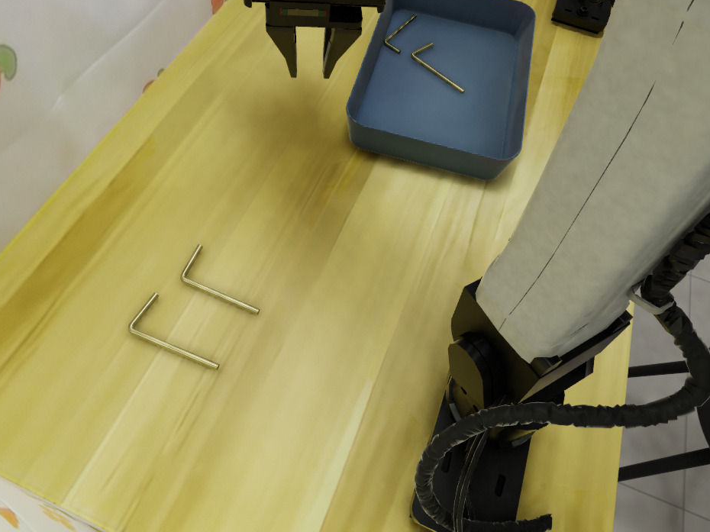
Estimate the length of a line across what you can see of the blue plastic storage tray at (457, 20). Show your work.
Real size ~ 18.3 cm
Opposite edges: (365, 55), (527, 97)
Apparent size = sqrt((527 - 365)**2 + (97 - 55)**2) = 167 px
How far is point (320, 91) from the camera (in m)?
0.573
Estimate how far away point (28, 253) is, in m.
0.446
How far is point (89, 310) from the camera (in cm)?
42.3
